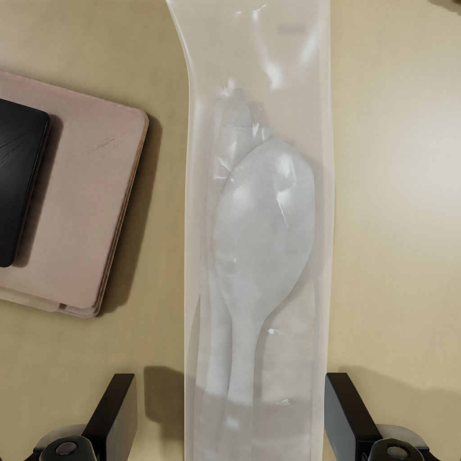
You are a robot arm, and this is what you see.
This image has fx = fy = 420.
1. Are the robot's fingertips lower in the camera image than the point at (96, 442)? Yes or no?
no
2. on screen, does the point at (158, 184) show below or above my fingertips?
above
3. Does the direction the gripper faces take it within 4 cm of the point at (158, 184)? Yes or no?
no
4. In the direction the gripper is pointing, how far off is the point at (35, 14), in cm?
0.5 cm
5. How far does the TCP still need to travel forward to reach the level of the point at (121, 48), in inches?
0.2 in
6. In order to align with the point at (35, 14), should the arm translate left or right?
left
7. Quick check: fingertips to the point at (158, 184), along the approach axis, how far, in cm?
0.5 cm
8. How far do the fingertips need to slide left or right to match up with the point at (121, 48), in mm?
left 36 mm
